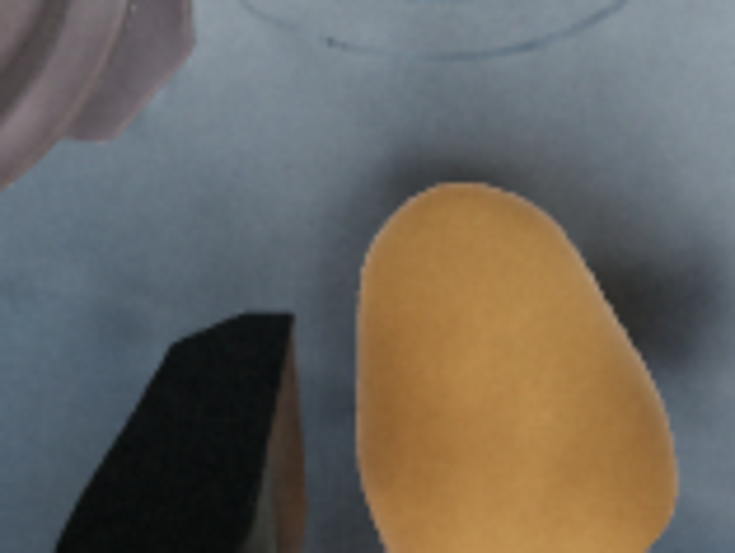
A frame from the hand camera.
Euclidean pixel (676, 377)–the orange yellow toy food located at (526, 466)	0.037 m
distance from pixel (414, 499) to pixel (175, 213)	0.041 m
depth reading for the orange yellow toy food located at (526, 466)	0.171 m
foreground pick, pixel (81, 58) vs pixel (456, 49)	Pixel (81, 58)
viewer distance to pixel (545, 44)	0.173 m
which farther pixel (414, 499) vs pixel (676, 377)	Pixel (676, 377)
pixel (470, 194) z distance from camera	0.173 m
